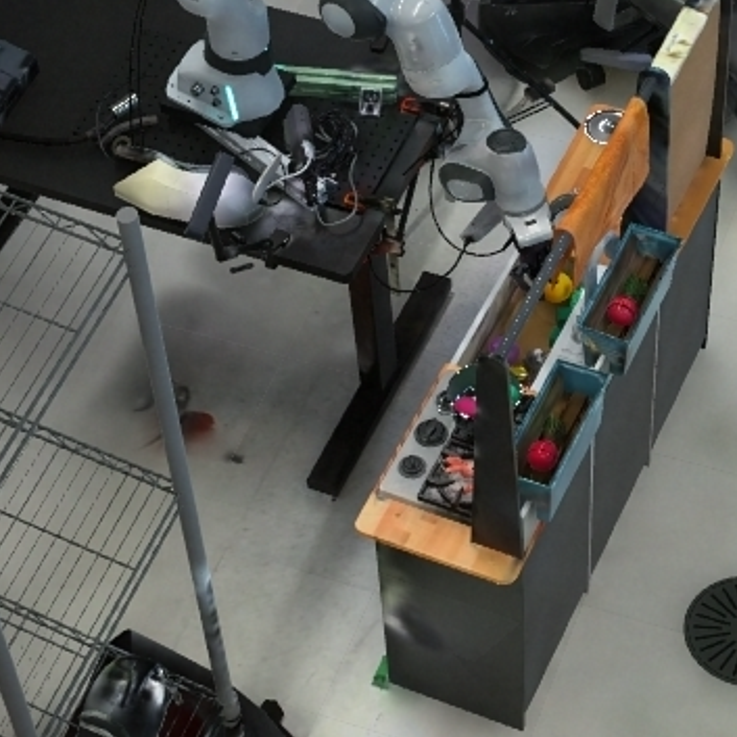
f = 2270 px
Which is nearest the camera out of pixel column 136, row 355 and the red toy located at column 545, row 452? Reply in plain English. Pixel column 136, row 355 and the red toy located at column 545, row 452 differ in depth, and the closer of them is the red toy located at column 545, row 452.
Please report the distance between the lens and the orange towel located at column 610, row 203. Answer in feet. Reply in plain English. From the look of it, the orange towel located at column 610, row 203 is 12.3 ft from the camera.
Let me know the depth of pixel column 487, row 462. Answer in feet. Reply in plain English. The z-distance from the camera to pixel column 487, row 462 is 12.0 ft.
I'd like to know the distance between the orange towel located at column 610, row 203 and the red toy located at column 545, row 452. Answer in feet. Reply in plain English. The segment joining the orange towel located at column 610, row 203 and the red toy located at column 545, row 452 has a length of 1.4 ft.
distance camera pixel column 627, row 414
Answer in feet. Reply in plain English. Looking through the camera, pixel column 627, row 414 is about 14.1 ft away.
